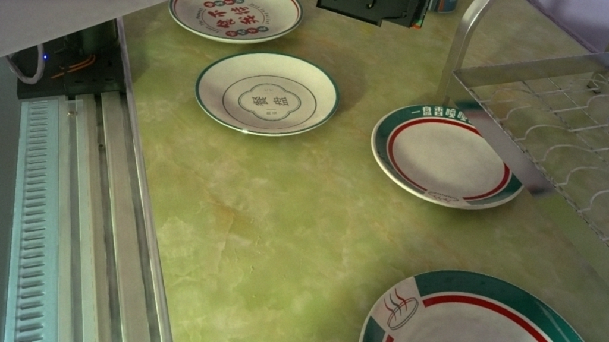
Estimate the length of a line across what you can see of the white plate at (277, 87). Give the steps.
True size ≈ 17.9 cm
Edges: (195, 93), (339, 93)
Size in the image = 339 − 195 = 144 px
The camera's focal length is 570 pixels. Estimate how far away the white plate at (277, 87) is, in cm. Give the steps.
Distance = focal length × true size / size in the image = 570 × 17.9 / 144 = 70.9 cm
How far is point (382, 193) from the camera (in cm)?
62.1
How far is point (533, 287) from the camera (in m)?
0.55
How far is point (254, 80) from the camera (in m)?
0.75
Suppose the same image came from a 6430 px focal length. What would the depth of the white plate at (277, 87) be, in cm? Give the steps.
Distance = focal length × true size / size in the image = 6430 × 17.9 / 144 = 799.3 cm
